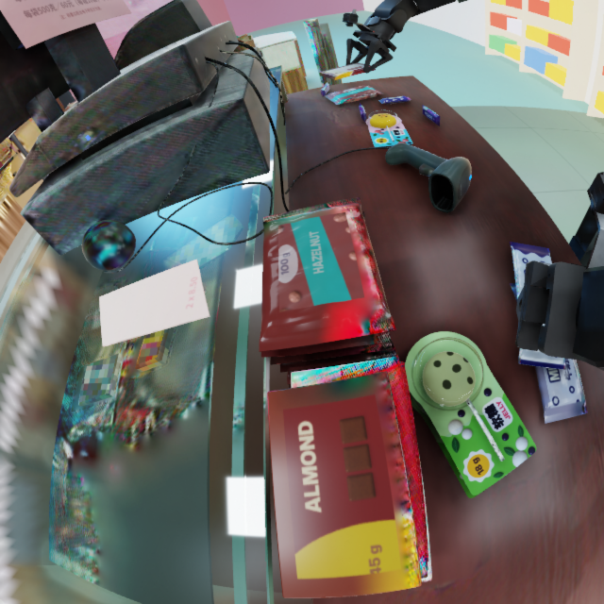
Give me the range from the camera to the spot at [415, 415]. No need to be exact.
10 inches

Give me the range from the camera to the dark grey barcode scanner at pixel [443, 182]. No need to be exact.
15 inches

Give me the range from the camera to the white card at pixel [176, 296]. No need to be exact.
11 inches

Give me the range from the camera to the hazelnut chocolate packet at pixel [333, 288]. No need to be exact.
8 inches

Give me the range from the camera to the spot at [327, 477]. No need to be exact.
5 inches

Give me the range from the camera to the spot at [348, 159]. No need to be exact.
20 inches

